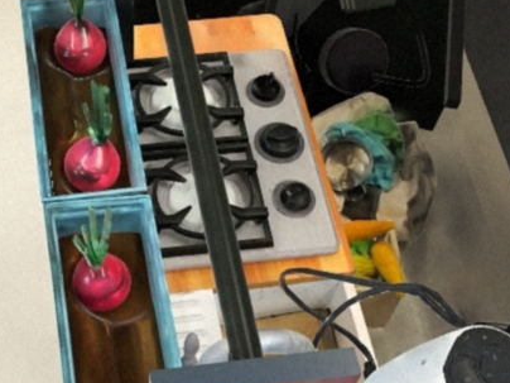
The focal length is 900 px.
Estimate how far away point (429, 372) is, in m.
0.57
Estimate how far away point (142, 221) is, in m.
0.84
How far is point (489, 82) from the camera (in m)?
1.85
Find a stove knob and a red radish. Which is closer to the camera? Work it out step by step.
Stove knob: pixel (275, 139), depth ≈ 103.8 cm
Red radish: pixel (106, 290), depth ≈ 79.8 cm
Compare the depths: 79.8 < 103.8
Closer to the camera: red radish
